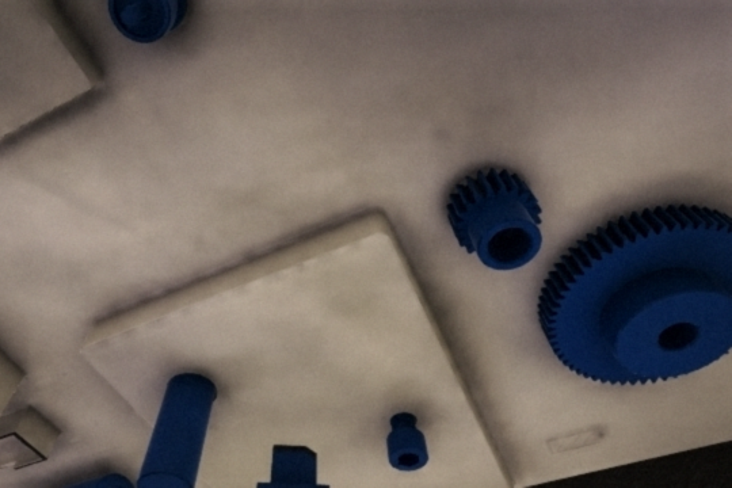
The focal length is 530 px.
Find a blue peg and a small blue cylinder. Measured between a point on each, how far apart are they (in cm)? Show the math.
Blue peg: pixel (172, 424), depth ~ 15.6 cm
Small blue cylinder: pixel (404, 454), depth ~ 17.5 cm
Offset across the image ~ 7.4 cm
Depth offset = 17.5 - 15.6 = 1.9 cm
Total distance = sqrt(offset across the image**2 + depth offset**2) = sqrt(7.4**2 + 1.9**2) = 7.6 cm
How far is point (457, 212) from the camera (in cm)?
14.0
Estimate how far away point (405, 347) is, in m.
0.163
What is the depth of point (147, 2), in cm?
11.1
